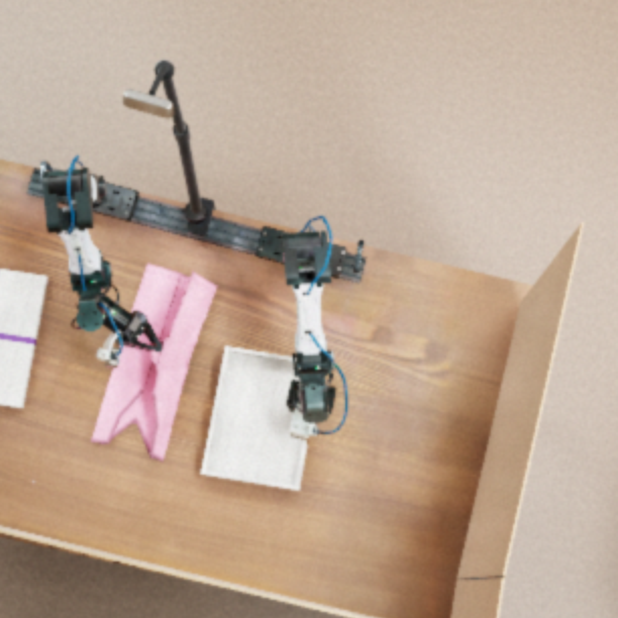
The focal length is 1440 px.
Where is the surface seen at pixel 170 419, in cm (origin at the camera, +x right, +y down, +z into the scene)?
(-31.1, 24.9, 327.3)

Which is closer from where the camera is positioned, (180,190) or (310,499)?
(310,499)

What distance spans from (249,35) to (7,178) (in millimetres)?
1120

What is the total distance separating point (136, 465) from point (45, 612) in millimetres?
870

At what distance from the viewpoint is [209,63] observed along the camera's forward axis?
4.225 metres

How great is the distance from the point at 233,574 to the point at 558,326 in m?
1.057

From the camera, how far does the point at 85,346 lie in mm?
3314

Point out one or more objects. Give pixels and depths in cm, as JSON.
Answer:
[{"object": "pink cloth", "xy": [152, 408], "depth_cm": 328.2}]

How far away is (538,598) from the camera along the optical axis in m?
3.935

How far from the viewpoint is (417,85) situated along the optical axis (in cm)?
421.8

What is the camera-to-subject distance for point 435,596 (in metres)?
3.210

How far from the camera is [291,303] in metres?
3.336

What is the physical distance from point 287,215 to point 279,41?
1.723 feet

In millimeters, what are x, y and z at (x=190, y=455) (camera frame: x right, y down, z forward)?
(-265, 330, 3268)

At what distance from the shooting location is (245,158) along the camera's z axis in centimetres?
417.1

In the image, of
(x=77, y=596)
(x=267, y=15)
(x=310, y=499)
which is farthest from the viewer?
(x=267, y=15)

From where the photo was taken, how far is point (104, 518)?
3.240m

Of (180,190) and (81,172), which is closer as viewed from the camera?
(81,172)
